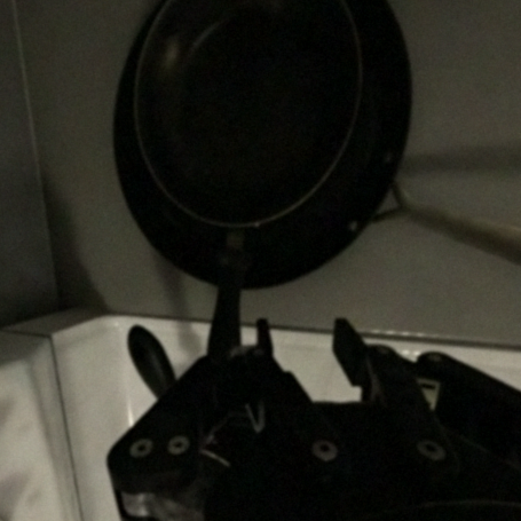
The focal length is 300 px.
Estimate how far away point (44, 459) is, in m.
0.29
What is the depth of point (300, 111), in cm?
26.9
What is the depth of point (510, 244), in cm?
20.0
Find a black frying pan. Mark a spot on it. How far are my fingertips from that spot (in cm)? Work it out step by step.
Where the fingertips would meet: at (300, 332), depth ≈ 17.4 cm
Black frying pan: at (274, 112), depth ≈ 27.6 cm
Forward = object depth - fingertip depth = 27.6 - 17.4 = 10.2 cm
Right of the fingertips ≈ -0.3 cm
Down from the fingertips ≈ -19.2 cm
Total distance = √(forward² + right² + down²) = √(10.2² + (-0.3)² + (-19.2)²) = 21.7 cm
